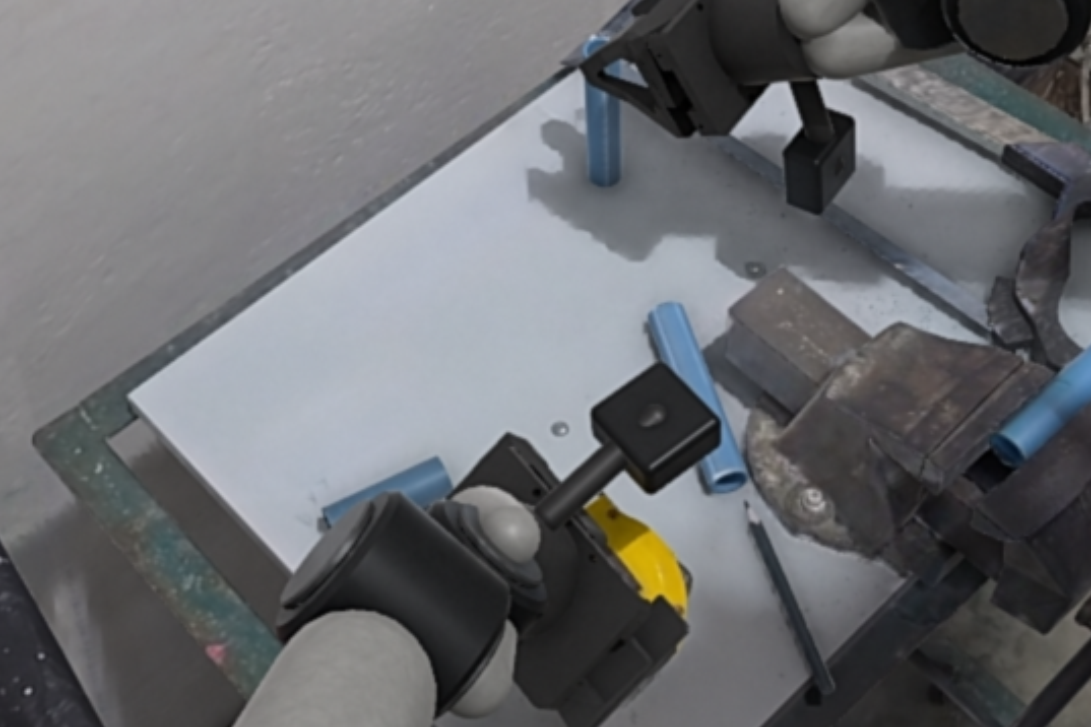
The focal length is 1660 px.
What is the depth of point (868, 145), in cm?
104.1
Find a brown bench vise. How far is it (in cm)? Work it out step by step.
Position in the image: (848, 429)
Edges: (837, 551), (905, 323)
Span in pixels = √((905 − 837)² + (551 − 323)²) = 238 px
Physical span ≈ 12.5 cm
Distance = focal length × physical span ÷ span in pixels = 1660 × 12.5 ÷ 238 = 87.2 cm
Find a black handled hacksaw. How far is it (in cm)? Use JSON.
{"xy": [1085, 173], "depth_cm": 98.3}
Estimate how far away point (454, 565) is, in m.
0.55
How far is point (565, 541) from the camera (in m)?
0.71
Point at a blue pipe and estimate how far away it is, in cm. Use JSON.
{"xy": [1077, 378], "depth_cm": 77.7}
